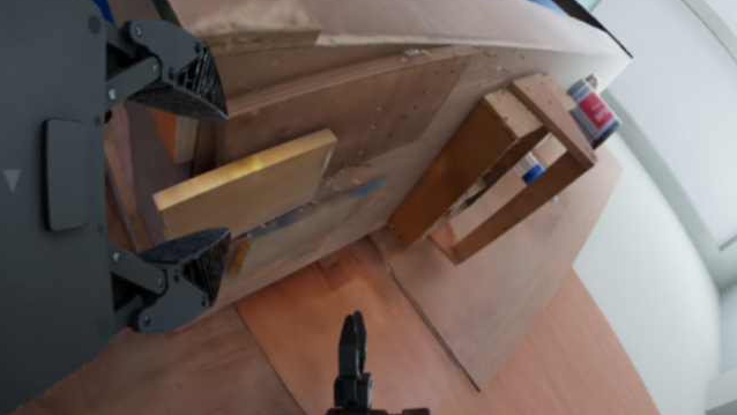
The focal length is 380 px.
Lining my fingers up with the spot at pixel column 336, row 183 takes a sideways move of 2.0cm right.
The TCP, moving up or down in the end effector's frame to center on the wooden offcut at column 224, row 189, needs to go 1.1cm down.
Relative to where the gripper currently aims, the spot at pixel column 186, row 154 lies 6.4cm left and 1.6cm up.
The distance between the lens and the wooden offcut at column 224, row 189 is 28.4cm.
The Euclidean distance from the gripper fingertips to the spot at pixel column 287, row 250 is 40.3cm.
